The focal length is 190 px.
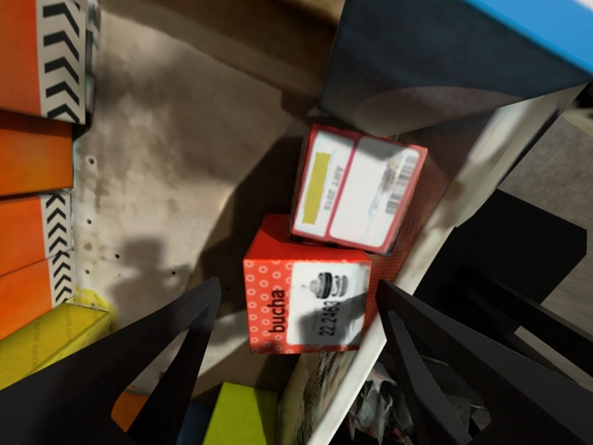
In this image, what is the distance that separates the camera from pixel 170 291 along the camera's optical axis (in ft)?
0.684

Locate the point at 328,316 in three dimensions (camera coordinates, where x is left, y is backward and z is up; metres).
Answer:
(-0.016, -0.099, -0.048)

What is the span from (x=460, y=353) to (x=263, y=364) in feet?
0.794

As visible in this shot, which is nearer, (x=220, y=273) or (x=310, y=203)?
(x=310, y=203)

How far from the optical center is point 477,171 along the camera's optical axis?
3.78 inches

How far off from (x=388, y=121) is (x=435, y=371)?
3.351 ft

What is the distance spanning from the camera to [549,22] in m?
0.041

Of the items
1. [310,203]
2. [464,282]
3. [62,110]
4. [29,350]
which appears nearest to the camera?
[310,203]

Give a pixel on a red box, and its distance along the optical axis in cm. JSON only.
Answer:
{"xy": [306, 285], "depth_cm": 9.3}

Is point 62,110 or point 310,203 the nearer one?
point 310,203

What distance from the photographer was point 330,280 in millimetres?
93

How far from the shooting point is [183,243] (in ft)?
0.638

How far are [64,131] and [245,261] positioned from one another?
0.659 ft

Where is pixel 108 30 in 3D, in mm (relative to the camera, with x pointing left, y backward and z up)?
(142, -147, 145)

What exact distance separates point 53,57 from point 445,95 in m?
0.226

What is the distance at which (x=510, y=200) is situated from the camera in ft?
1.802

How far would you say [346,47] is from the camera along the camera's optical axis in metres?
0.069

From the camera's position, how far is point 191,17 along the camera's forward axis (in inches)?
5.67
